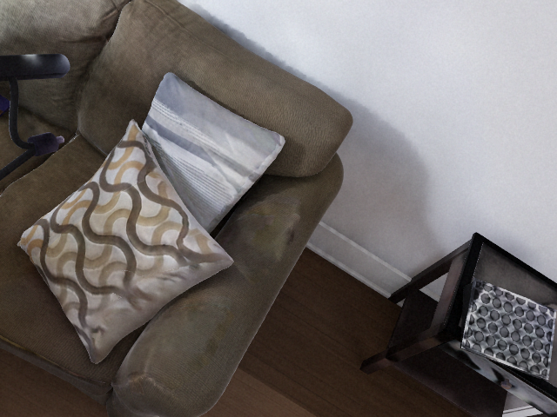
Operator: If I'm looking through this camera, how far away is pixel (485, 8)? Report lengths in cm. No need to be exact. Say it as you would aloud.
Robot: one hundred twenty-two centimetres
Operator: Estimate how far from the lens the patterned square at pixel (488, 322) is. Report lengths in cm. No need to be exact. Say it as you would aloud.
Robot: one hundred fifty-six centimetres
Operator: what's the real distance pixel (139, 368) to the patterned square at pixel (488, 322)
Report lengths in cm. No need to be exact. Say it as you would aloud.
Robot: one hundred two centimetres
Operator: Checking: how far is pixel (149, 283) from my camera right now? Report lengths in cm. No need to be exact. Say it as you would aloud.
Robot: one hundred twenty-two centimetres
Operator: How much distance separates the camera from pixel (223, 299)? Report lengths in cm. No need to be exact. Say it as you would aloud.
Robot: one hundred twenty-four centimetres
